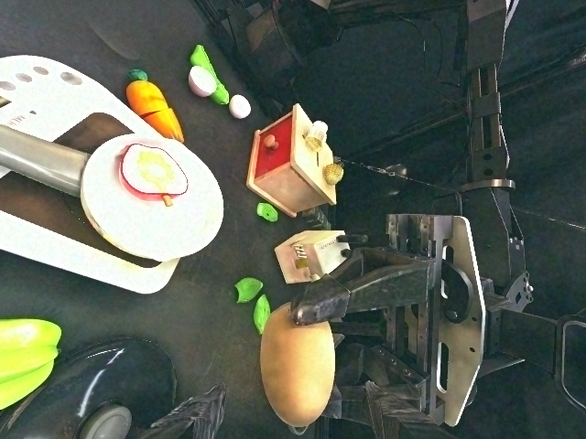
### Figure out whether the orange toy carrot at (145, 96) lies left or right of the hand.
left

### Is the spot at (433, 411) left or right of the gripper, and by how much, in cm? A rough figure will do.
right: 10 cm

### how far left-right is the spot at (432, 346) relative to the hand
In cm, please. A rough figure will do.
right: 9 cm

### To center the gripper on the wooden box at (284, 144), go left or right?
left

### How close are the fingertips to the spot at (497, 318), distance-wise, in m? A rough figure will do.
approximately 0.14 m

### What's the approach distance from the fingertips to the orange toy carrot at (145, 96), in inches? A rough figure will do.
approximately 6 in

